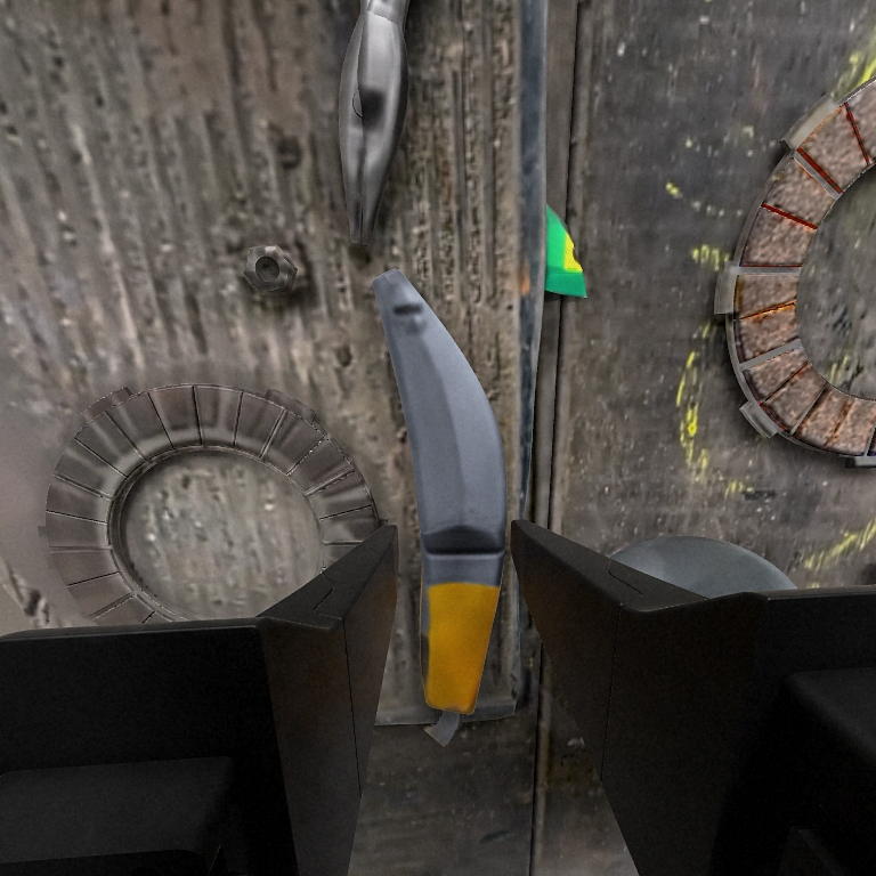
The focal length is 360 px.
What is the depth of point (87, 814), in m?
0.032
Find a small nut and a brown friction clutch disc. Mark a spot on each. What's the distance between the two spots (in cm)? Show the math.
Small nut: pixel (254, 256), depth ≈ 8.9 cm
Brown friction clutch disc: pixel (760, 339), depth ≈ 10.5 cm
Difference in the image plane ≈ 14.0 cm
Depth difference = 10.5 − 8.9 = 1.6 cm
Total distance = √(difference in the image plane² + depth difference²) = √(14.0² + 1.6²) = 14.1 cm
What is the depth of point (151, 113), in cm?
8.5
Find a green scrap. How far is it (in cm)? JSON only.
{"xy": [557, 274], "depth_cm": 9.9}
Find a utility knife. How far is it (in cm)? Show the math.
Location: (469, 451)
Opposite edges: (417, 508), (507, 497)
Size in the image = √((507 − 417)² + (508 − 497)²) = 91 px
True size ≈ 2.4 cm
Depth = focal length × true size / size in the image = 360 × 2.4 / 91 = 9.5 cm
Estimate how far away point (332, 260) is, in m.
0.094
